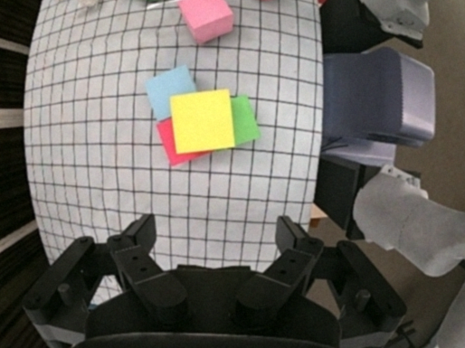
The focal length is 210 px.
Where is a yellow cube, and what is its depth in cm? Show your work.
Location: (194, 122)
Edge pixels: (172, 124), (232, 117)
Apparent size = √((232 − 172)² + (124 − 117)²) = 60 px
True size ≈ 7.1 cm
Distance from the camera = focal length × true size ÷ apparent size = 210 × 7.1 ÷ 60 = 24.9 cm
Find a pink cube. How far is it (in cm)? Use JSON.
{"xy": [200, 15], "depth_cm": 26.8}
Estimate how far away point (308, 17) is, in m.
0.32
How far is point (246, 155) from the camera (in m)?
0.39
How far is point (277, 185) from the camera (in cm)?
40.3
